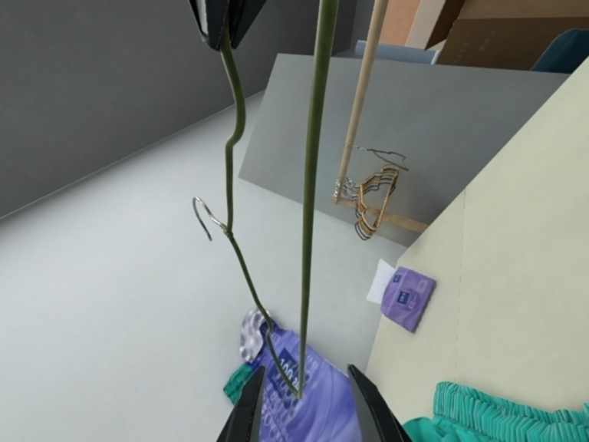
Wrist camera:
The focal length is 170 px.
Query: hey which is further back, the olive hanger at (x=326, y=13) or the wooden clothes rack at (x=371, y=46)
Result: The wooden clothes rack is further.
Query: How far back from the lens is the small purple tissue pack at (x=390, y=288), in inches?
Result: The small purple tissue pack at (x=390, y=288) sits about 16.1 inches away.
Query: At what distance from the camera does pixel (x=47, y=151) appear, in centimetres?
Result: Estimated at 106.4 centimetres.
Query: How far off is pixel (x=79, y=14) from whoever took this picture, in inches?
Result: 38.4 inches or so.
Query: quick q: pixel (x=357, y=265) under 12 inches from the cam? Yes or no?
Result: No
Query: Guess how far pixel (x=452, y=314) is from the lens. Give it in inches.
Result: I'd estimate 10.9 inches.
